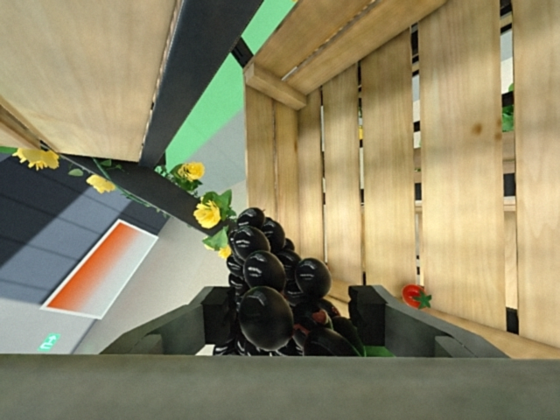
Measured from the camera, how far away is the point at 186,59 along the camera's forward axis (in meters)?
0.064

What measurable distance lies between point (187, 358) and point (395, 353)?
0.072 m

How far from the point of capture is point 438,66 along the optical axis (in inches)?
8.33

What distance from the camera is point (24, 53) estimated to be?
63mm

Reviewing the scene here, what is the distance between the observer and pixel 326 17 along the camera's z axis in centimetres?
21.8

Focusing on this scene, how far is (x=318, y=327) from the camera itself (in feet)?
0.252

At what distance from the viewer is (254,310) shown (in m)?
0.063

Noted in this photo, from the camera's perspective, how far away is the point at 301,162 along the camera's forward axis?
15.00 inches

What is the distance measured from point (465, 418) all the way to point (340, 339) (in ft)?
0.153

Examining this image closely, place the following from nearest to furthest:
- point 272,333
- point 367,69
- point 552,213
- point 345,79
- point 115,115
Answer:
point 272,333, point 115,115, point 552,213, point 367,69, point 345,79

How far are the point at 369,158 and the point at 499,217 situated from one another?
156 mm

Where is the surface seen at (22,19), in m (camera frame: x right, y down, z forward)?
(-0.078, -0.058, 0.052)

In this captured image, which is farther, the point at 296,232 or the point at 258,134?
the point at 296,232

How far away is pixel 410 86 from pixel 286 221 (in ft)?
0.924

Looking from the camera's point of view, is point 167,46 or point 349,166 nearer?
point 167,46

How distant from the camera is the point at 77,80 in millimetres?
77

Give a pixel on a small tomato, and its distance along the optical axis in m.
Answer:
[411, 294], 0.215 m

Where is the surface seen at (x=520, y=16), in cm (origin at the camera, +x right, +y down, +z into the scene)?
(23.3, -18.8, 16.7)
